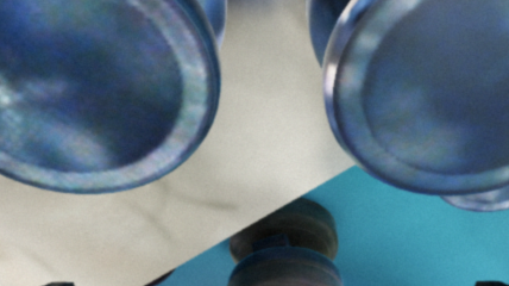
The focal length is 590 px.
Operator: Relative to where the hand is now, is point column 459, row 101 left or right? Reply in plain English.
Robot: Relative to the end effector, point column 459, row 101 falls on the right.
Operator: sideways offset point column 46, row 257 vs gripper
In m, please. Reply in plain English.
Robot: The horizontal offset in the image from the tool tip to point column 46, row 257 is 0.079 meters left.
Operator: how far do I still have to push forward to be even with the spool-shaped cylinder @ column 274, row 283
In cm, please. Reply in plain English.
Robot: The spool-shaped cylinder @ column 274, row 283 lies ahead of the gripper tips, along the gripper axis, by 9.5 centimeters.
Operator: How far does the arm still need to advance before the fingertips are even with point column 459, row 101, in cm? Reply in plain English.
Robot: The along-axis distance from the fingertips to point column 459, row 101 works out to 1.6 centimeters.
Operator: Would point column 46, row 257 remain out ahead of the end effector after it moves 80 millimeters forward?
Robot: No.
